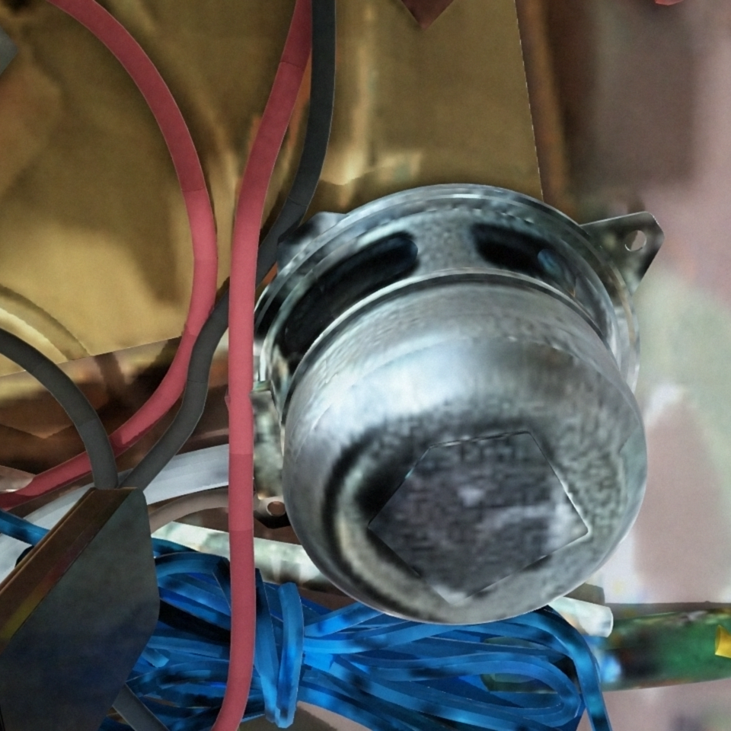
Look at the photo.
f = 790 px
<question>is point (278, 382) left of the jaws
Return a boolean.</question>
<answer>true</answer>
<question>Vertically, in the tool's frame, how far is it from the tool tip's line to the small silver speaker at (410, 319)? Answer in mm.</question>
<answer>up: 26</answer>
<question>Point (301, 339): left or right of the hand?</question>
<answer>left</answer>
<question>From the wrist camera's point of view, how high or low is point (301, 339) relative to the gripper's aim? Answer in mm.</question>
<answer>up: 17</answer>
